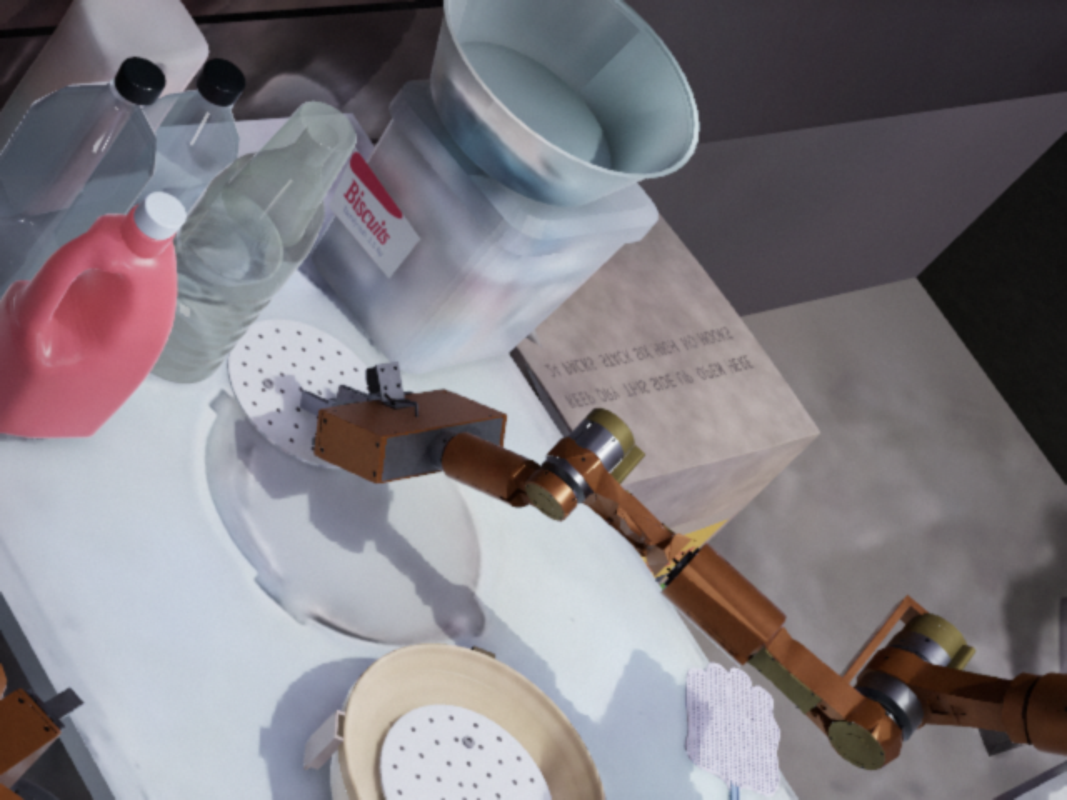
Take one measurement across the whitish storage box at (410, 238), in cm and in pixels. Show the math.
Actual span ≈ 24.9 cm
Edges: (333, 197), (550, 313)
Span in the image = √((550 - 333)² + (313 - 197)²) = 246 px
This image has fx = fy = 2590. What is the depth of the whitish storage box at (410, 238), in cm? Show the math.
Distance = focal length · actual span / span in the image = 2590 · 24.9 / 246 = 262.2 cm
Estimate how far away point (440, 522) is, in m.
2.395
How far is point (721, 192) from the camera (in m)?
3.609
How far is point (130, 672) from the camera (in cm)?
208.6
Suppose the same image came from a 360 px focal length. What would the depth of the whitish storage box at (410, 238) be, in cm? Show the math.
Distance = focal length · actual span / span in the image = 360 · 24.9 / 246 = 36.4 cm
